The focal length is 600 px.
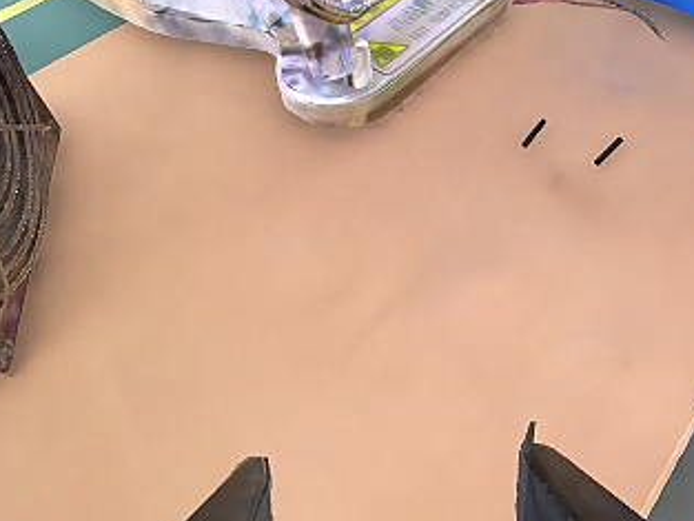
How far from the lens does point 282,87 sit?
10.45 inches

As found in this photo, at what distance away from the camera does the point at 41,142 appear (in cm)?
25.2

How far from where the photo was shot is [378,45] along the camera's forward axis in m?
0.275

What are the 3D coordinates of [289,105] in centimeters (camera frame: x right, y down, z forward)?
(-2.6, -7.2, 27.2)

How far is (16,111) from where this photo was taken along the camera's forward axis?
0.811 feet

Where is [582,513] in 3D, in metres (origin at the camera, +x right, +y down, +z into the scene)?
(0.023, 0.025, 0.061)

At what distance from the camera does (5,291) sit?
20.8 centimetres

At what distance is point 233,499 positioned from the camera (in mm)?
69

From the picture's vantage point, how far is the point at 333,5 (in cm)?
21.0

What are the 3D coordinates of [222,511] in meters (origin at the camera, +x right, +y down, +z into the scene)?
(-0.013, 0.026, 0.066)

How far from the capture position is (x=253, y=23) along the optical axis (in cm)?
28.7

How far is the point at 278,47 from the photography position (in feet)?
0.917
